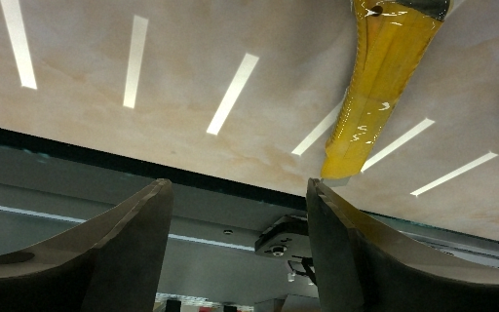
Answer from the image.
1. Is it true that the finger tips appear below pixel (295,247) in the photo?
No
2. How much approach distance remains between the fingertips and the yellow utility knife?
Around 1.1 inches
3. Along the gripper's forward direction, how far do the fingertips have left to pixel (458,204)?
Around 1.9 inches
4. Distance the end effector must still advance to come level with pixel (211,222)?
Around 2.3 inches
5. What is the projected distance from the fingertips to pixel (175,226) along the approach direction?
Around 2.4 inches
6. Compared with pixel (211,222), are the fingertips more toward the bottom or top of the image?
Top
